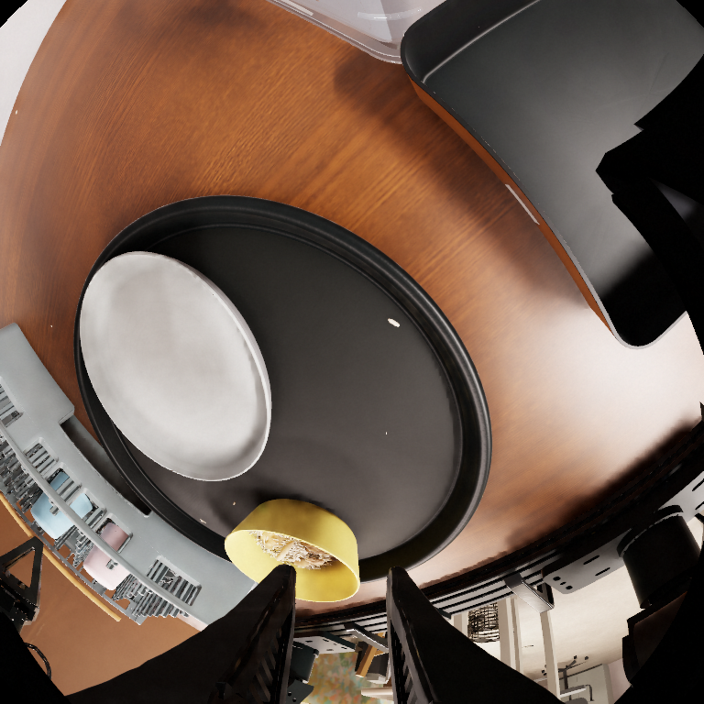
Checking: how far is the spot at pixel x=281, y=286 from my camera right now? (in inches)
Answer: I'd say 7.3 inches.
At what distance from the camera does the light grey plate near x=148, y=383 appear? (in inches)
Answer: Depth: 9.3 inches.
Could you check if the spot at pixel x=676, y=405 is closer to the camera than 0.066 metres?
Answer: no
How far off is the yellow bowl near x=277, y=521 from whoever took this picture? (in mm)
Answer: Approximately 219 millimetres.
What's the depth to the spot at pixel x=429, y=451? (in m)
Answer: It's roughly 0.212 metres from the lens.
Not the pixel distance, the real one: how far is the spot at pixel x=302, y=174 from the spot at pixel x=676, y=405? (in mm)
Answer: The distance is about 311 millimetres.
